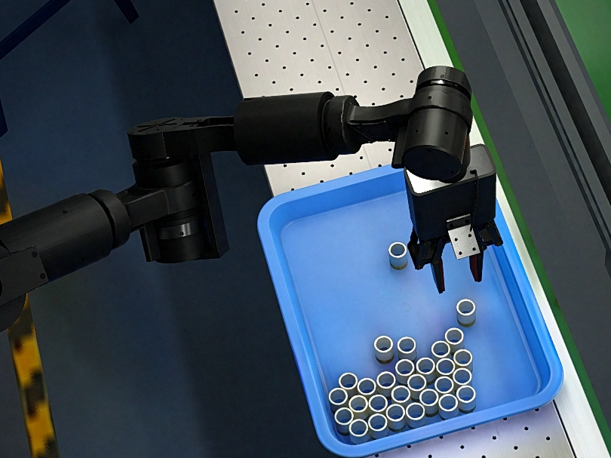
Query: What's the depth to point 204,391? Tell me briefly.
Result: Depth: 288 centimetres.
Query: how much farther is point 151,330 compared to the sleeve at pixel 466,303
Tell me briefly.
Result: Something like 89 centimetres.
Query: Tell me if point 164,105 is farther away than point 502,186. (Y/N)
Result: Y.
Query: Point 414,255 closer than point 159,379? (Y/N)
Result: Y.
